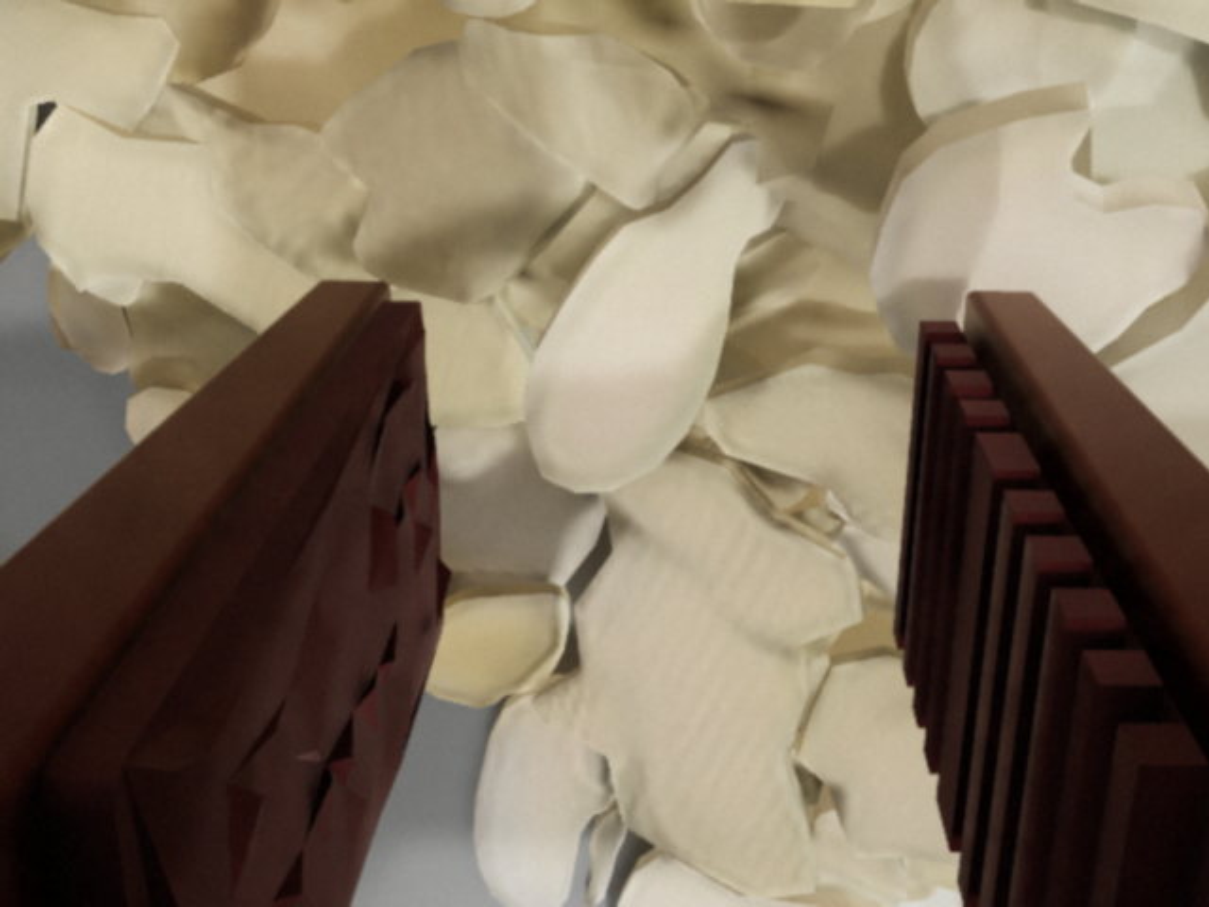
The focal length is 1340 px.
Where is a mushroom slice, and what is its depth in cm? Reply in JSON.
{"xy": [652, 369], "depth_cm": 11.7}
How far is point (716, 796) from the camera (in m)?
0.162
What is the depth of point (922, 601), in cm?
7.2
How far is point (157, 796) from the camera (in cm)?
3.7
